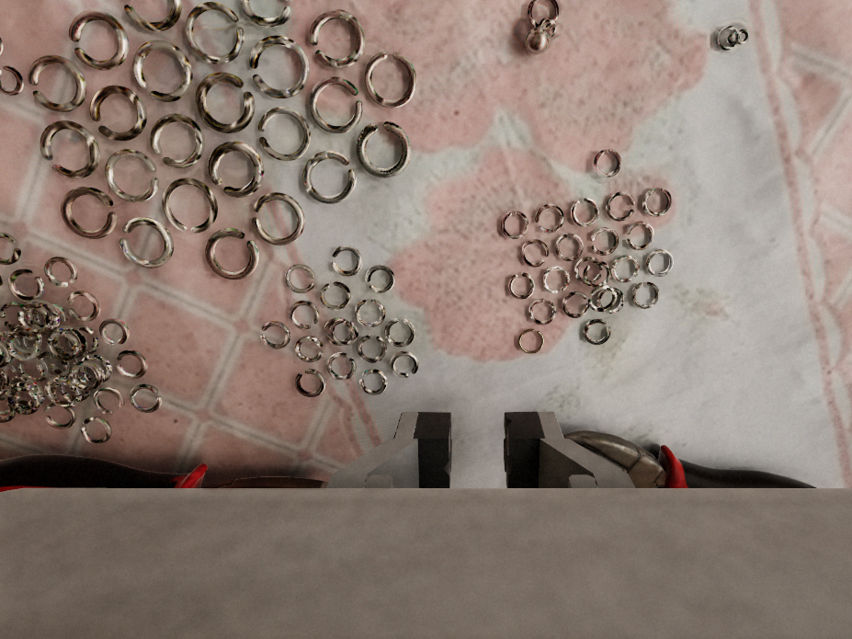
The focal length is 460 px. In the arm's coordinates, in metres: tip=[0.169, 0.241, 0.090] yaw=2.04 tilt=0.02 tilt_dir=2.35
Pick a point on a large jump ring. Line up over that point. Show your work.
Large jump ring: at (265, 119)
Going straight down, the gripper lands at: (475, 402)
Error right in the image ≈ -0.061 m
Error up in the image ≈ 0.092 m
Image right, in the arm's axes = (cos(yaw), sin(yaw)) = (cos(2.04), sin(2.04)) = (-0.452, 0.892)
Image up, in the arm's axes = (-sin(yaw), cos(yaw)) = (-0.892, -0.452)
Move = error right · image right + error up · image up = -0.061 · (-0.452, 0.892) + 0.092 · (-0.892, -0.452) = (-0.054, -0.096) m
Target = tip + move = (0.169, 0.241) + (-0.054, -0.096) = (0.115, 0.145) m
Length of the move = √((-0.054)² + (-0.096)²) = 0.110 m
Lined up before the move (within 0.02 m)? 0.110 ≥ 0.02, so no
